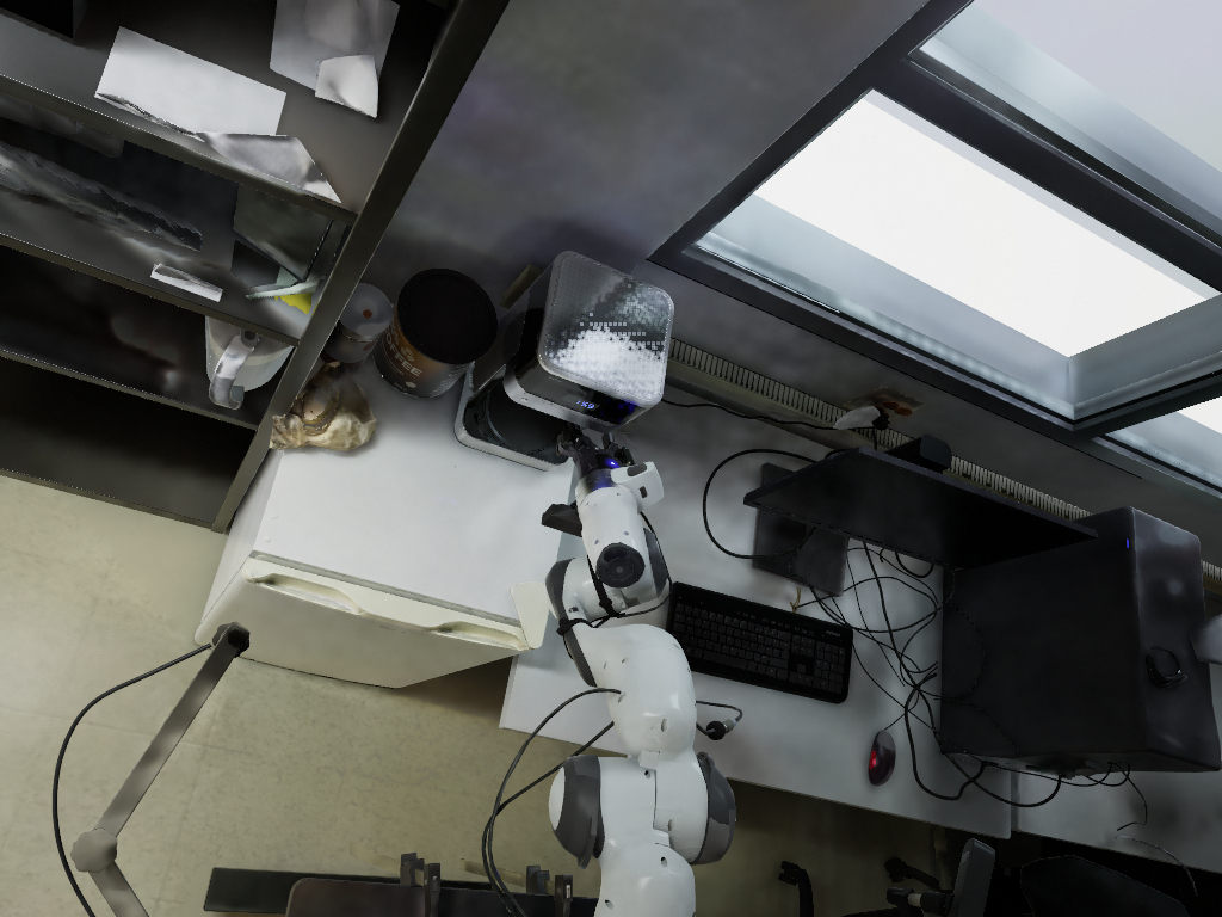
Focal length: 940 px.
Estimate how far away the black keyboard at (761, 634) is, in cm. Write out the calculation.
True size ≈ 16.4 cm
Endpoints: (749, 683), (769, 605)
Size in pixels = √((769 - 749)² + (683 - 605)²) = 81 px
Distance from the camera = focal length · true size / size in pixels = 940 · 16.4 / 81 = 190.3 cm
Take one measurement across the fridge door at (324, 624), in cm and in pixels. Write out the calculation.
True size ≈ 47.4 cm
Endpoints: (219, 597), (477, 665)
Size in pixels = √((477 - 219)² + (665 - 597)²) = 267 px
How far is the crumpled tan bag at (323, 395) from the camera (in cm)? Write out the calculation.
True size ≈ 13.3 cm
Endpoints: (323, 447), (324, 362)
Size in pixels = √((324 - 323)² + (447 - 362)²) = 85 px
Distance from the camera = focal length · true size / size in pixels = 940 · 13.3 / 85 = 147.1 cm
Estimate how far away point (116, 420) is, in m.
2.08
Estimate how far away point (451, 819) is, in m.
2.23
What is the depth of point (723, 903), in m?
2.50
